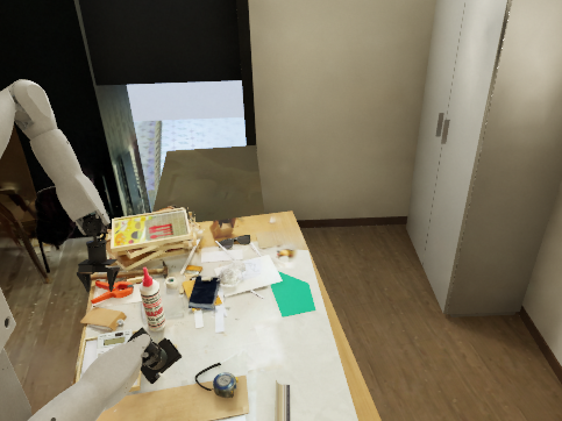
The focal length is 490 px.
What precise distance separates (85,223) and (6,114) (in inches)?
15.21

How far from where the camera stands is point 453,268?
2.712m

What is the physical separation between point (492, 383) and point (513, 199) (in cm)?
94.3

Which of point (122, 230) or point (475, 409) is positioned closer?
point (122, 230)

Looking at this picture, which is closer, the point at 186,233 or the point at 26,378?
the point at 186,233

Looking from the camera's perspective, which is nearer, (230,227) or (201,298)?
(201,298)

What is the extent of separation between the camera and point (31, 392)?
2546 mm

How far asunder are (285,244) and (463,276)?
1.218m

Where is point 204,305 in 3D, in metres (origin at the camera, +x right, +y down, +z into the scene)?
(-0.272, 0.336, 1.751)

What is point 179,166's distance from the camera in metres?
2.848

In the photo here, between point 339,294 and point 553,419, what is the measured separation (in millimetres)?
1292

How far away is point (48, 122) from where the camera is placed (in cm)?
150.1

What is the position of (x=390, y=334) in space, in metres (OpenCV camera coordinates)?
(0.625, 0.709, 2.828)

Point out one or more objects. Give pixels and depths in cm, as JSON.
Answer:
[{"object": "crumpled plastic bag", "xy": [233, 277], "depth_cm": 186.2}, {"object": "brown block", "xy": [98, 315], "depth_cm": 171.8}, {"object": "dark blue pouch", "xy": [205, 297], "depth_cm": 178.7}, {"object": "blue tape measure", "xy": [225, 383], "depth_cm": 142.9}]

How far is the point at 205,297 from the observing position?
178.7cm

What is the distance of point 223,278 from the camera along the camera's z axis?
1.858 meters

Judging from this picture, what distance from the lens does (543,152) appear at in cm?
235.3

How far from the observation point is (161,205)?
248.8 centimetres
